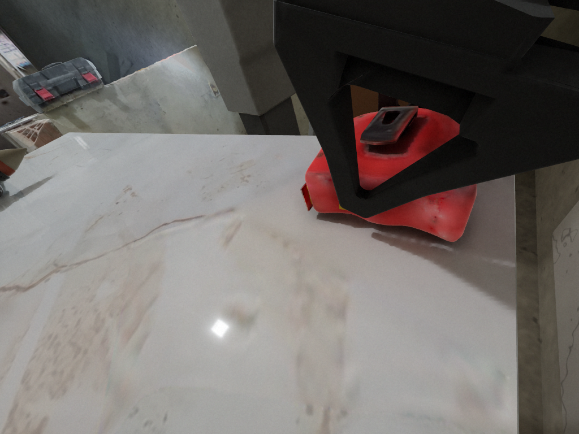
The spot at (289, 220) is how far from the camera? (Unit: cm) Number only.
14.0
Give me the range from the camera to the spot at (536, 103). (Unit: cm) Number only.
3.6
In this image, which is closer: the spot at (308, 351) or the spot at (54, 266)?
spot at (308, 351)
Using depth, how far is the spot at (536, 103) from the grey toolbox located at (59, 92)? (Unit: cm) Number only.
176.3
